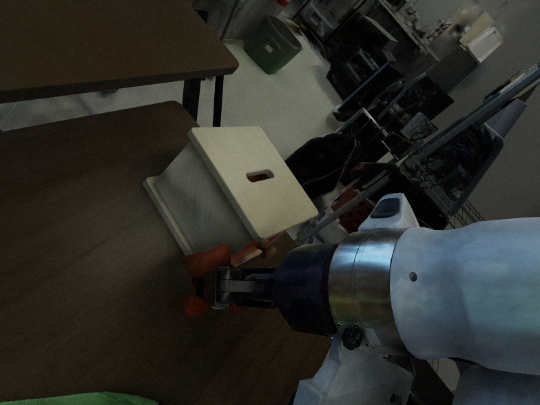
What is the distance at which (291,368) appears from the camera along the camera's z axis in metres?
0.519

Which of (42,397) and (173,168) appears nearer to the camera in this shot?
(42,397)

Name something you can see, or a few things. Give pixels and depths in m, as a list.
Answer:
- wooden box [222,193]: 0.462 m

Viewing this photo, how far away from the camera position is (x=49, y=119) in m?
1.394

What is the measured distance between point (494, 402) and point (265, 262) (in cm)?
38.4

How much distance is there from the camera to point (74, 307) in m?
0.373

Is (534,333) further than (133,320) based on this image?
No

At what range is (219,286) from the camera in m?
0.333

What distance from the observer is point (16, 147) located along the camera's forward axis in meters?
0.425

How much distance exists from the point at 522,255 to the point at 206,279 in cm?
24.6

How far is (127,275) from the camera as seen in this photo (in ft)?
1.411

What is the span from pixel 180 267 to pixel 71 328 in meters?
0.149

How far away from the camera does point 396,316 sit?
0.843 ft

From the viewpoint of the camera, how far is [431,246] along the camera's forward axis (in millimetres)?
260

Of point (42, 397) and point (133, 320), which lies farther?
point (133, 320)

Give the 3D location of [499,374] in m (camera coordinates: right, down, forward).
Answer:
(0.138, 0.104, 0.260)

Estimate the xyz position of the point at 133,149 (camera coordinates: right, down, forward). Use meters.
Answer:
(-0.183, -0.071, 0.547)

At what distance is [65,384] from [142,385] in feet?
0.229
